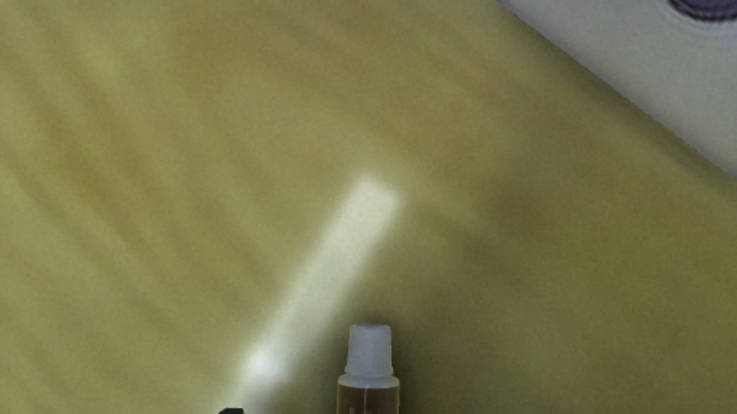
Query: sideways and vertical correction to aim the gripper at pixel (708, 153)?
A. right by 3.0 inches, then down by 0.9 inches B. left by 3.0 inches, then up by 0.9 inches C. left by 3.0 inches, then down by 0.9 inches D. right by 3.0 inches, then up by 0.9 inches
Result: D.
Query: sideways and vertical correction to aim the gripper at pixel (567, 82)?
A. right by 1.8 inches, then up by 1.4 inches B. left by 1.8 inches, then down by 1.4 inches C. right by 1.8 inches, then down by 1.4 inches D. left by 1.8 inches, then up by 1.4 inches
Result: A.
Query: sideways and vertical correction to aim the gripper at pixel (136, 158)?
A. left by 2.0 inches, then down by 0.9 inches B. left by 2.0 inches, then up by 0.9 inches C. right by 2.0 inches, then up by 0.9 inches D. right by 2.0 inches, then down by 0.9 inches
Result: B.
